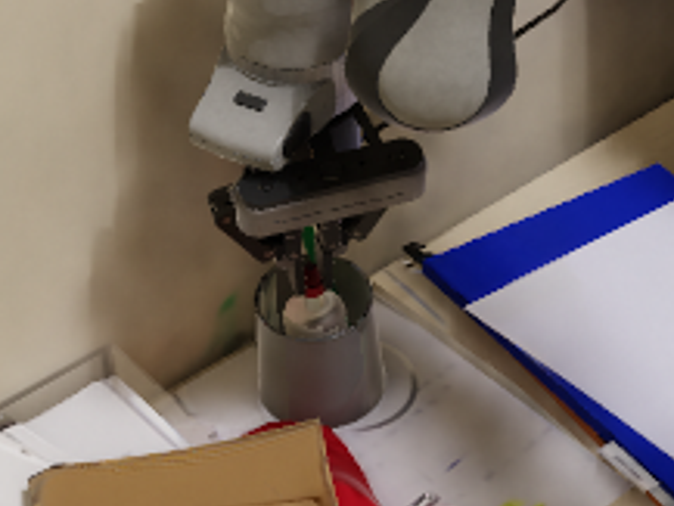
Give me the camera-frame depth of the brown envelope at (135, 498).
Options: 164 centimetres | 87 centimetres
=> 164 centimetres
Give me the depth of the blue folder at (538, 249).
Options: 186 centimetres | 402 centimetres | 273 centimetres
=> 186 centimetres
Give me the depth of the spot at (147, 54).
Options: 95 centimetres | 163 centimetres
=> 163 centimetres
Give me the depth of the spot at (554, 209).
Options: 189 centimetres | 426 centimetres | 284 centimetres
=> 189 centimetres
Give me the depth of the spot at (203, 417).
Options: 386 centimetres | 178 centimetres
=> 178 centimetres
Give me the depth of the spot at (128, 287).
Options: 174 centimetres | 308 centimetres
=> 174 centimetres
